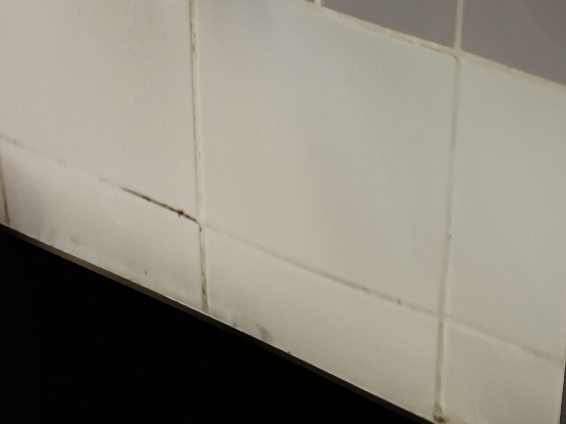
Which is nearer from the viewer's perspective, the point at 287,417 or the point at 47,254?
the point at 287,417

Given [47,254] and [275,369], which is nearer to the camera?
[275,369]

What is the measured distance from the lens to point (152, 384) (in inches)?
54.09

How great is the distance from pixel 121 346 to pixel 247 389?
0.428ft

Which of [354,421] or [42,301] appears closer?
[354,421]

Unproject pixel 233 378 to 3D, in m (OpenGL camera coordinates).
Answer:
(-0.039, -0.131, -1.306)

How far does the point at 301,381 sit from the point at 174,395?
0.149 meters

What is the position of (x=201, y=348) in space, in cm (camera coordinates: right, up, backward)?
(-6.4, -10.8, -131.1)

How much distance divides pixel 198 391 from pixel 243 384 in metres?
0.055

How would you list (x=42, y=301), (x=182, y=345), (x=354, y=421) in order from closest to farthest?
(x=354, y=421) → (x=182, y=345) → (x=42, y=301)

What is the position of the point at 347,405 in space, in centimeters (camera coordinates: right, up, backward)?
(4.8, -14.4, -124.0)

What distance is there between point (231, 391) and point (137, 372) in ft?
0.331

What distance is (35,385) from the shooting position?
147.9 centimetres

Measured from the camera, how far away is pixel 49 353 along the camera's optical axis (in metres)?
1.441

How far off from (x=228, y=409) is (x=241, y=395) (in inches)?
0.99

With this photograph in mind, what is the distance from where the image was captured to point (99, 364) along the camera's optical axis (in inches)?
55.28

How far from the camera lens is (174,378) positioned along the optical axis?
1351 mm

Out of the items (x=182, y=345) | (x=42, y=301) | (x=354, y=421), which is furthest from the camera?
(x=42, y=301)

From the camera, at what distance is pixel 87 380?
142.7cm

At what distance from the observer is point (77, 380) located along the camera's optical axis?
1436mm

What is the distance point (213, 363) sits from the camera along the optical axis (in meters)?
1.311

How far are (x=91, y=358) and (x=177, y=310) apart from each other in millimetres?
137

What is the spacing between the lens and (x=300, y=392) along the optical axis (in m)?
1.265
